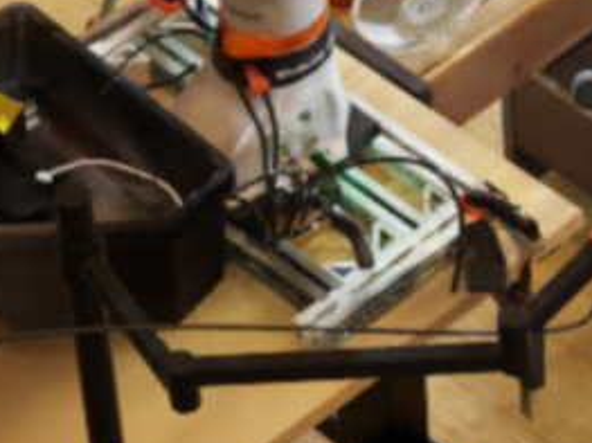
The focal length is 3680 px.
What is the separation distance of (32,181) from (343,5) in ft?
2.158

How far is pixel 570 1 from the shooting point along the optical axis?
4.232 meters

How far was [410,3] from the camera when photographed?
427.8 cm

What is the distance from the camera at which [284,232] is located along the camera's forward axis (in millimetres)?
3749

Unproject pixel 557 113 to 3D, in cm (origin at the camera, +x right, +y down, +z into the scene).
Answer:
(33.7, -13.9, 474.0)

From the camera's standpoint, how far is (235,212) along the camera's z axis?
12.604 ft

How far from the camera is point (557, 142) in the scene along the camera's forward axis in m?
4.782

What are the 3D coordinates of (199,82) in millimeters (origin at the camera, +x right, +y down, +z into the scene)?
(-101, -146, 3860)

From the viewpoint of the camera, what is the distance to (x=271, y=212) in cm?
374.4

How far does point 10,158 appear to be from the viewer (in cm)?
381.3

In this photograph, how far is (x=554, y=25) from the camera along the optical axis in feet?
13.897

